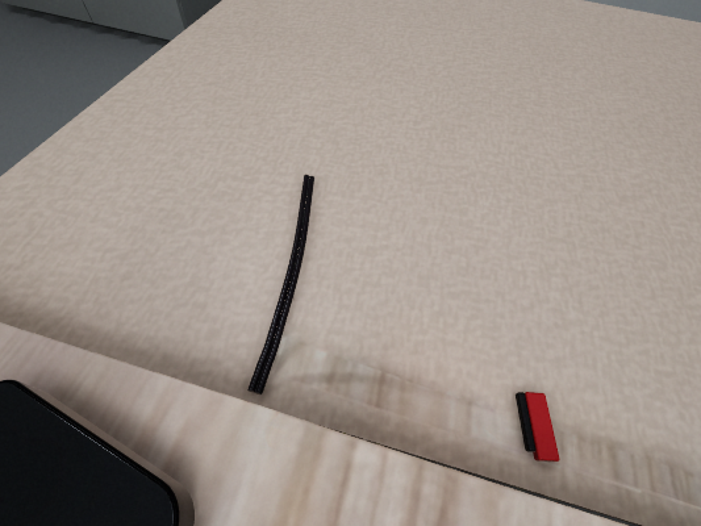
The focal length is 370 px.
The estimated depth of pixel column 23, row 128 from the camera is 1.30 m.
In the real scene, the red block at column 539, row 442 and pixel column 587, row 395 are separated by 0.05 m, point to point.
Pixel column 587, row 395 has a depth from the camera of 0.22 m.
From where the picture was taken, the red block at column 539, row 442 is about 0.19 m away.
